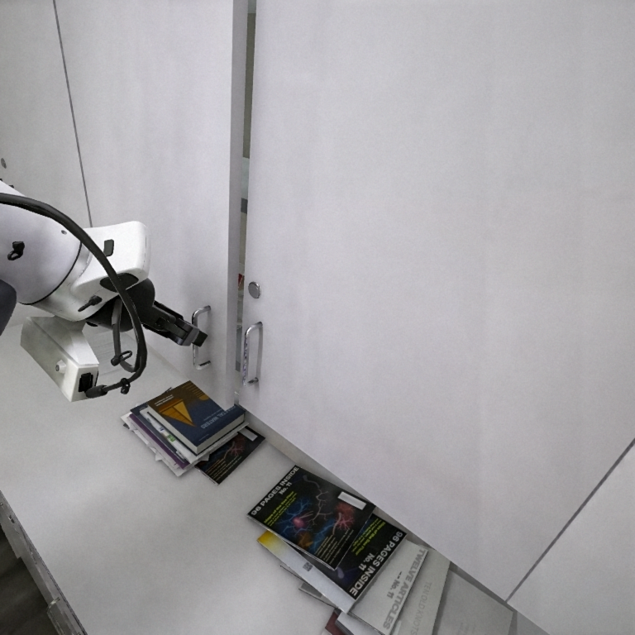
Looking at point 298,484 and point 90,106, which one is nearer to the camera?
point 90,106

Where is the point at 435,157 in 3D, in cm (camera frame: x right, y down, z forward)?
(10.0, -13.6, 30.7)

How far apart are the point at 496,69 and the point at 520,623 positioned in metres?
1.042

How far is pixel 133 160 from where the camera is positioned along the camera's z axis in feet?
1.821

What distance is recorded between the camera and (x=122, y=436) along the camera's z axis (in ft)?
3.612

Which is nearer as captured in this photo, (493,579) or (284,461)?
(493,579)

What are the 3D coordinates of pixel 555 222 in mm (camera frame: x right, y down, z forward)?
(178, -72, 271)

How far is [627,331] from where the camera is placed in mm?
265

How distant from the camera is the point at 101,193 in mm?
666

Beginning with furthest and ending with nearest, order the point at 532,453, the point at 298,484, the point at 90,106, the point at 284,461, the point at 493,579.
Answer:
the point at 284,461 > the point at 298,484 > the point at 90,106 > the point at 493,579 > the point at 532,453

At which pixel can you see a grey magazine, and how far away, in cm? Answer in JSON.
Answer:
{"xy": [417, 623], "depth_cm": 70.0}

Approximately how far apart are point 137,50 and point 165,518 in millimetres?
968

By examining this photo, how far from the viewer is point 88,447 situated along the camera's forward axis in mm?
1050

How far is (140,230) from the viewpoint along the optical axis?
14.32 inches

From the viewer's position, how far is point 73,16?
0.546 metres

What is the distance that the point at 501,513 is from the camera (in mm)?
377

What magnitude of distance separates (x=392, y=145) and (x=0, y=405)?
4.618ft

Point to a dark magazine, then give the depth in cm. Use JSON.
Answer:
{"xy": [340, 520], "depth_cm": 89.6}

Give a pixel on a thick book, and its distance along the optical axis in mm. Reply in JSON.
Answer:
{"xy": [185, 417], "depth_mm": 1089}

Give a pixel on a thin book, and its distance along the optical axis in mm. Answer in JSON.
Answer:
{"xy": [160, 428], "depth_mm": 1089}

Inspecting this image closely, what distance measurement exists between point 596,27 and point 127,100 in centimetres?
54.7
